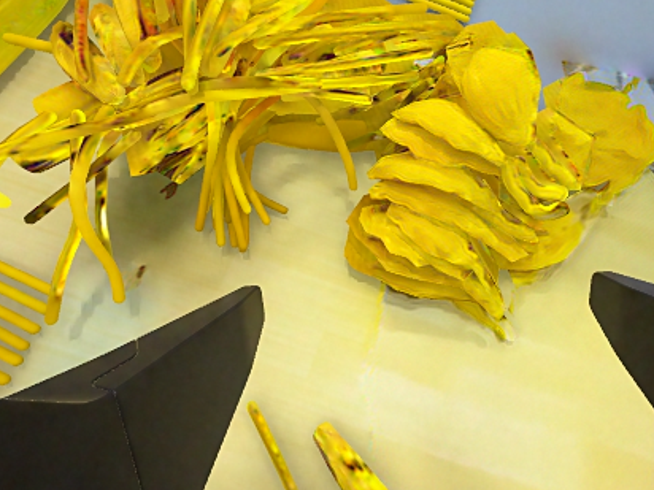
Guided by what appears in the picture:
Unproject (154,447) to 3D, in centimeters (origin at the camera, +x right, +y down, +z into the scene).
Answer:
(-2.6, 3.1, 7.1)

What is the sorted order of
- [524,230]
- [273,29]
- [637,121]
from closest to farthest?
[273,29], [524,230], [637,121]

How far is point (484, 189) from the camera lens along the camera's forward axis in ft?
0.794

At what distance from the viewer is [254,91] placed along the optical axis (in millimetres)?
233

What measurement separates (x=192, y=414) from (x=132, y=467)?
0.015 m

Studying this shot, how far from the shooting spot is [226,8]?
226 millimetres

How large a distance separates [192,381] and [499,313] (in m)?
0.251

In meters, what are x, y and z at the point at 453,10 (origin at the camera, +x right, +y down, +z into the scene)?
(0.136, -0.251, 0.389)

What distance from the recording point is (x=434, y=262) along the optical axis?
264 mm

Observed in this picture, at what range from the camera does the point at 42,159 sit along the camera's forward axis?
226 mm

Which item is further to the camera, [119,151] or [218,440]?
[119,151]

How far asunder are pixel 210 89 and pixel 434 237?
161 mm

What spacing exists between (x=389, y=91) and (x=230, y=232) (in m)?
0.156

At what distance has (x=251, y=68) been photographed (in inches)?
13.74

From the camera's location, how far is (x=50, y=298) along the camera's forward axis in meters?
0.269

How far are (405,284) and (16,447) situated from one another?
25.9 cm

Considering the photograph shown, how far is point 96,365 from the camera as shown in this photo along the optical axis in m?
0.071

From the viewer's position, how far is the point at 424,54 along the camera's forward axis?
0.261 meters

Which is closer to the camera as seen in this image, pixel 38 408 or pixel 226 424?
pixel 38 408

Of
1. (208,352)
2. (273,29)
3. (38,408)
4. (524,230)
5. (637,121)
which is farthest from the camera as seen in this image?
(637,121)

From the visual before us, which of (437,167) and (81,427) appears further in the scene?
(437,167)

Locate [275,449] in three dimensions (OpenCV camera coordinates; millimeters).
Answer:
(-28, 122, 264)

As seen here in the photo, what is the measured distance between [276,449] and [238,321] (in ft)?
0.655
